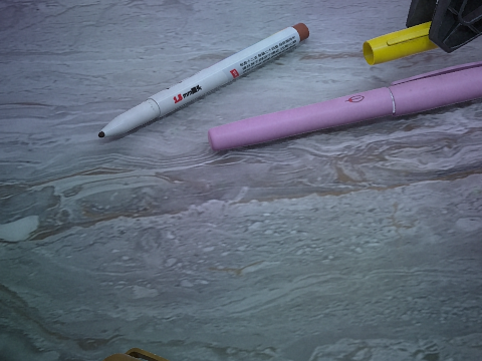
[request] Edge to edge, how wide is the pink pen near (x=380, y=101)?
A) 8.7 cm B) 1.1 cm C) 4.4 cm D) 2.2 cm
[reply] B
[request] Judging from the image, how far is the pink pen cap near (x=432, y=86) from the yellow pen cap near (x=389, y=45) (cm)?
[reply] 2.6 cm
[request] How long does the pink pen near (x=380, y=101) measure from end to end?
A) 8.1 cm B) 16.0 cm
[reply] A
